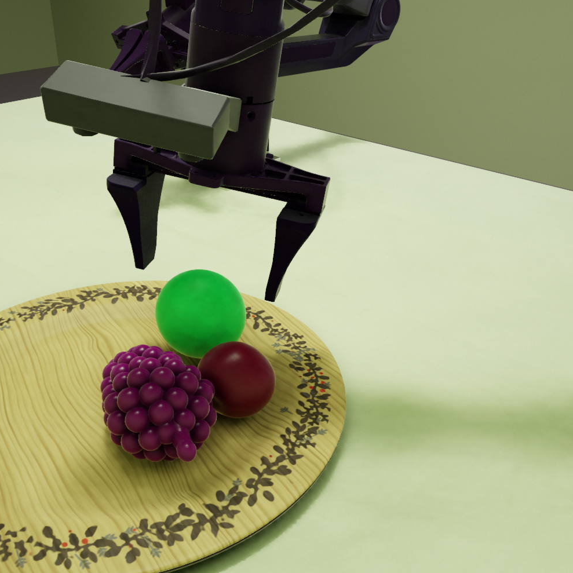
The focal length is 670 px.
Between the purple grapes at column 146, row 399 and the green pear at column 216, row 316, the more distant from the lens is the green pear.
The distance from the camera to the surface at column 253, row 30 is 0.377m.
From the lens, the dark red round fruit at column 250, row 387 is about 0.423m away.
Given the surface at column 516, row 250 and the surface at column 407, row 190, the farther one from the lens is the surface at column 407, row 190.
